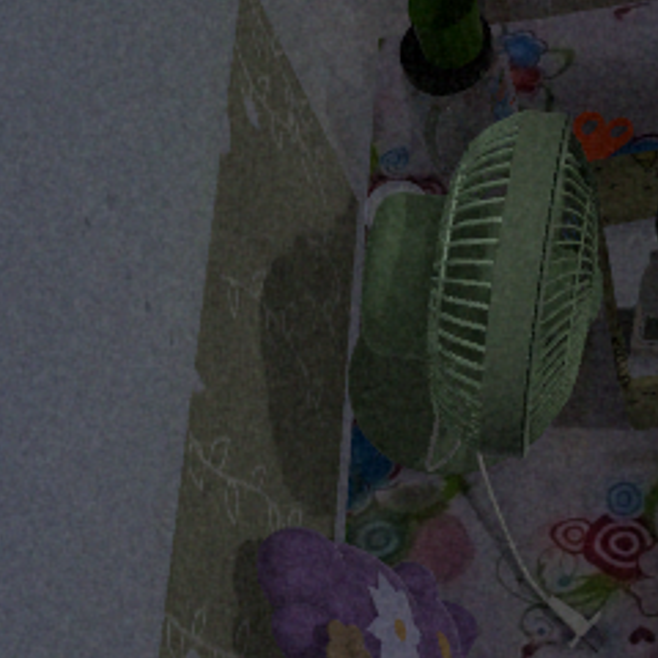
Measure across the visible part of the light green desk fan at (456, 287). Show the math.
Actual size ~ 15.4 cm
Edges: (362, 274), (600, 308)
Apparent size = sqrt((600 - 362)**2 + (308 - 274)**2) = 240 px
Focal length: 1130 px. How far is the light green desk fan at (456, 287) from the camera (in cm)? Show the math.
Depth = focal length * actual size / apparent size = 1130 * 15.4 / 240 = 72.5 cm
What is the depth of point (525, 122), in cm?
67.9
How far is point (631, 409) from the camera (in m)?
0.872
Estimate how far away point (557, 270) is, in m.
0.714
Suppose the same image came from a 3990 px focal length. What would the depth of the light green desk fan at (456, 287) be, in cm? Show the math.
Depth = focal length * actual size / apparent size = 3990 * 15.4 / 240 = 256.0 cm
